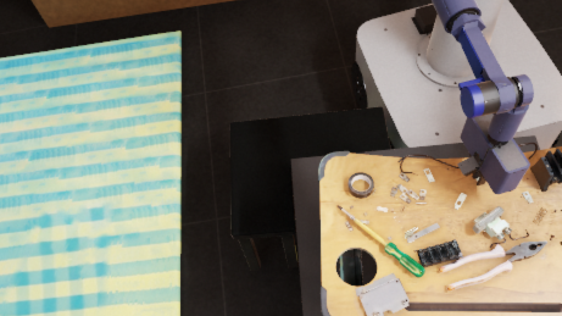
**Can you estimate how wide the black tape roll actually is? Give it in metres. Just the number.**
0.056

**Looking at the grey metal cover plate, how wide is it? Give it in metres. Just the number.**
0.060

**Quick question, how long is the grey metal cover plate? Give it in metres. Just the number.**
0.085

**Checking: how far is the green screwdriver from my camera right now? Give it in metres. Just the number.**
1.020

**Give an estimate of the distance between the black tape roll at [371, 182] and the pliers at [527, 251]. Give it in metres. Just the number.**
0.324

